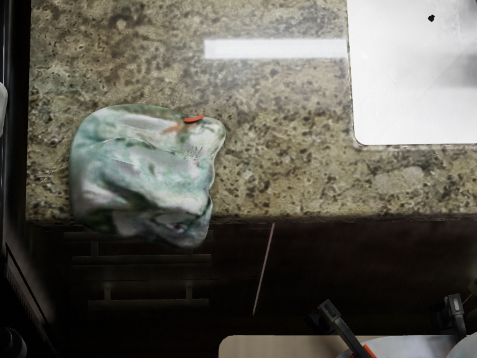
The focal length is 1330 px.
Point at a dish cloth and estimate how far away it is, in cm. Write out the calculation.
Location: (158, 199)
Edge pixels: (69, 157), (211, 186)
Size in the image = √((211 − 69)² + (186 − 157)²) = 145 px
Physical size ≈ 17.6 cm
Depth = focal length × physical size / size in the image = 1330 × 17.6 / 145 = 161.4 cm
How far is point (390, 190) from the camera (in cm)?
161.7
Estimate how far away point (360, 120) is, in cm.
180.8
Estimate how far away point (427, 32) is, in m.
1.854
